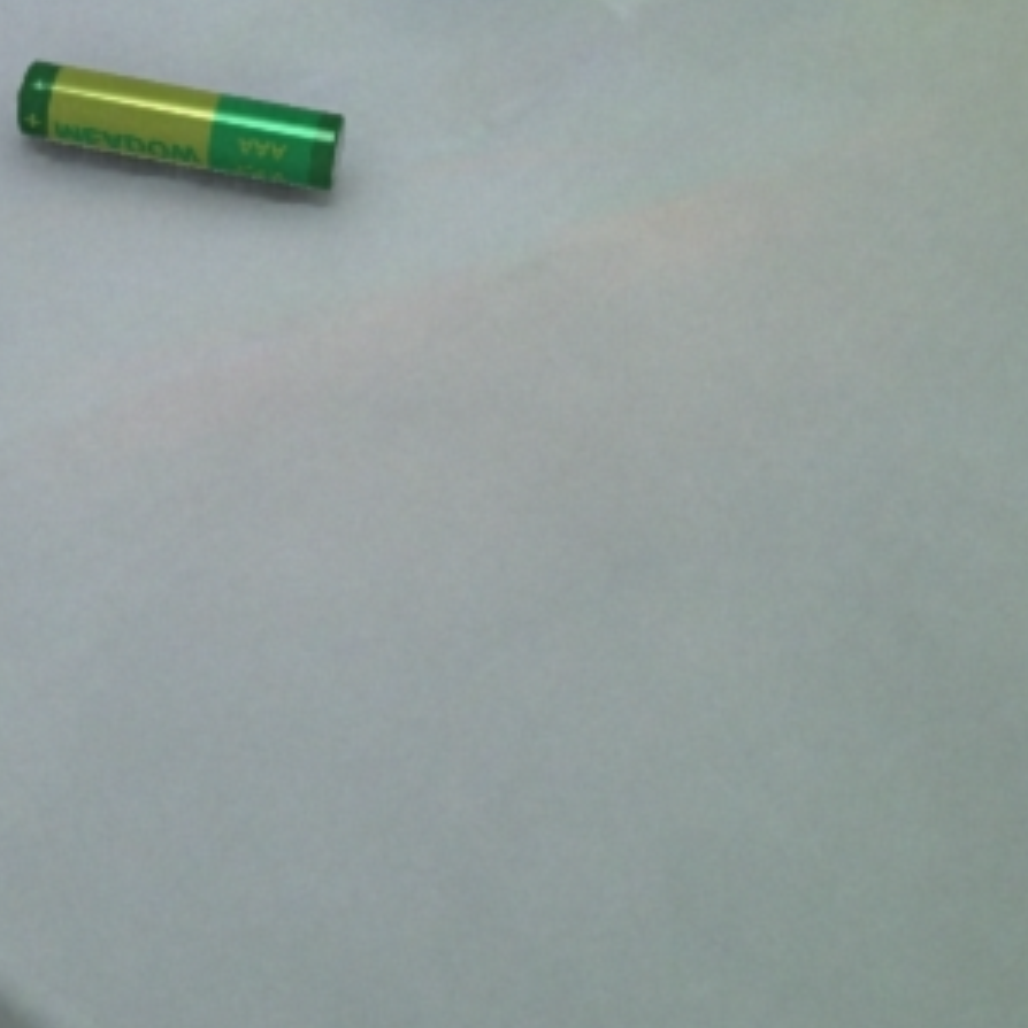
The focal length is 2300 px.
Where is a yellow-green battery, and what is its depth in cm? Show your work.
Position in the image: (50, 105)
Edges: (17, 95), (341, 154)
Size in the image = sqrt((341 - 17)**2 + (154 - 95)**2) = 329 px
Real size ~ 4.3 cm
Depth = focal length * real size / size in the image = 2300 * 4.3 / 329 = 30.1 cm
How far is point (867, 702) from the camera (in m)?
0.240
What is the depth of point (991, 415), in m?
0.279
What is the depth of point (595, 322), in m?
0.287
